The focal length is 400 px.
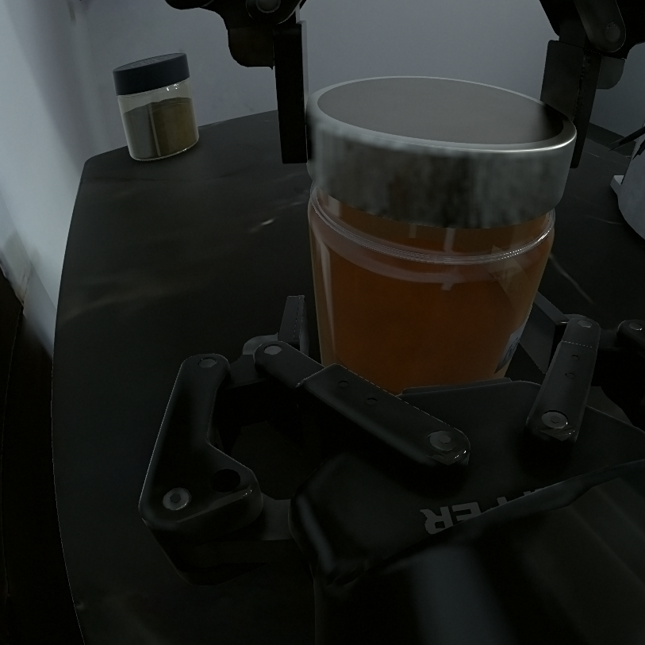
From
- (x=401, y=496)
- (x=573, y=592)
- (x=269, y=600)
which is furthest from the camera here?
(x=269, y=600)

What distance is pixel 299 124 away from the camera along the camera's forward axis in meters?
0.094

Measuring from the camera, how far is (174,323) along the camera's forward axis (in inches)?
8.55

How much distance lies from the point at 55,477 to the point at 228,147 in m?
0.369

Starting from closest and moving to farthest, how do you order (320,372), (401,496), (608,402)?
(401,496), (320,372), (608,402)

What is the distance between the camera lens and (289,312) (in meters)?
0.142

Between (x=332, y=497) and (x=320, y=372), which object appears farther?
(x=320, y=372)

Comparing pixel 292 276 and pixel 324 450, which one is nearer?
pixel 324 450

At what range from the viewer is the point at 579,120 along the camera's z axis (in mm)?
88

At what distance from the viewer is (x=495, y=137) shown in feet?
0.246

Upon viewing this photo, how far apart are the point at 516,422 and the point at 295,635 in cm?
10.2

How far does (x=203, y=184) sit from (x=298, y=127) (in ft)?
0.910

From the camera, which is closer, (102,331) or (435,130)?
(435,130)

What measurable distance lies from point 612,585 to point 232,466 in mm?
66

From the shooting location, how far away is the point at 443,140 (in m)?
0.073

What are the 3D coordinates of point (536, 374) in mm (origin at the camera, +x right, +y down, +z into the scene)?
(103, 28, 176)

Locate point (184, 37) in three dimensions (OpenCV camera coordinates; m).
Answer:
(-0.686, -1.301, 1.486)

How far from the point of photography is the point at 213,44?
1562mm

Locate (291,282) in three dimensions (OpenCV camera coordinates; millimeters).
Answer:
(-18, -23, 237)

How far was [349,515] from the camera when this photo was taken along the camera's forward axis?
0.220ft

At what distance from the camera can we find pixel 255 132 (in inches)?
17.24

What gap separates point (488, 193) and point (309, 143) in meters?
0.047

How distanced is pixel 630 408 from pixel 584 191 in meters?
0.289
